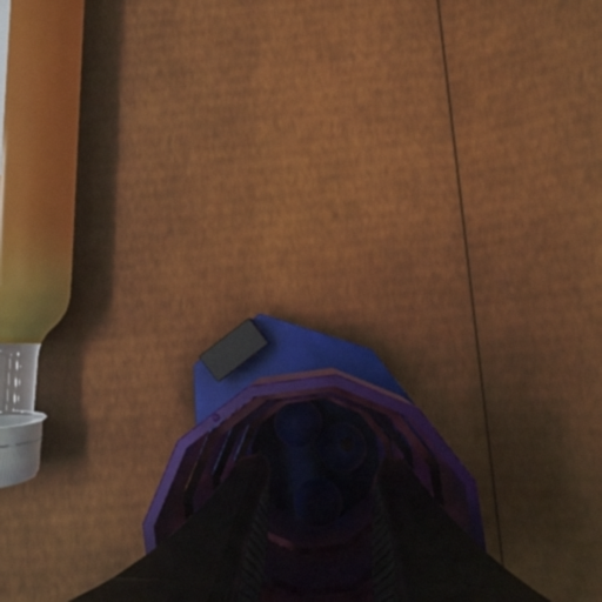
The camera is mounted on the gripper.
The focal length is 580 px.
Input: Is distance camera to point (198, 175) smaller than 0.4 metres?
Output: yep
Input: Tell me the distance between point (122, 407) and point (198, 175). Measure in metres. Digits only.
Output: 0.088
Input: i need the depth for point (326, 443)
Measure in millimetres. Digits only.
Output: 175
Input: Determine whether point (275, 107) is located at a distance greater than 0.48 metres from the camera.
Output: nope
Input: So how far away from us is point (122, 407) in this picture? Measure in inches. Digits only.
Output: 8.0
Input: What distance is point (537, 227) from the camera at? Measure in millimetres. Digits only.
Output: 193
